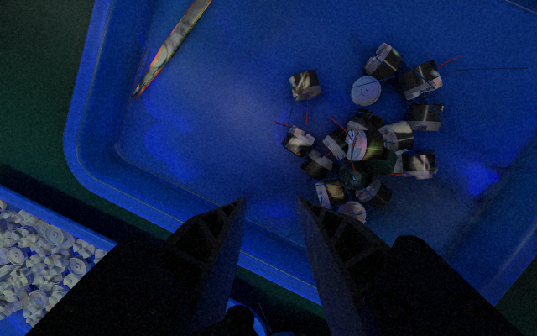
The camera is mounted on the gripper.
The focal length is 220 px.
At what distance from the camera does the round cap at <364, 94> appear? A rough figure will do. 6 in.
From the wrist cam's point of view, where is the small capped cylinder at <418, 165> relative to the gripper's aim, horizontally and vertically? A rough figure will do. Right: 4 in / up: 1 in.
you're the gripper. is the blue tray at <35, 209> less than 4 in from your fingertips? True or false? False.
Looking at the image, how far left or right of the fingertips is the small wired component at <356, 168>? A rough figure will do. Right: 2 in.
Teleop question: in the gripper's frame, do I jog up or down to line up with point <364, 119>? Up.
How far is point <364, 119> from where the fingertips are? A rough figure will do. 3 in.
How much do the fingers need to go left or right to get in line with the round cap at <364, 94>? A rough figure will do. Right: 3 in.
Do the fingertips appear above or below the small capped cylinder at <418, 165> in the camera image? Below.
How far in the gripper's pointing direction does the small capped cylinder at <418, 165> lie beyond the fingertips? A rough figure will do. 1 in.
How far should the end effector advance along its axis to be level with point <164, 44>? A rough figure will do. 3 in.
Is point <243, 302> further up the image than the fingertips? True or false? False.
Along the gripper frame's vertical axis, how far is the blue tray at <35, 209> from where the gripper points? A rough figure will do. Down: 1 in.
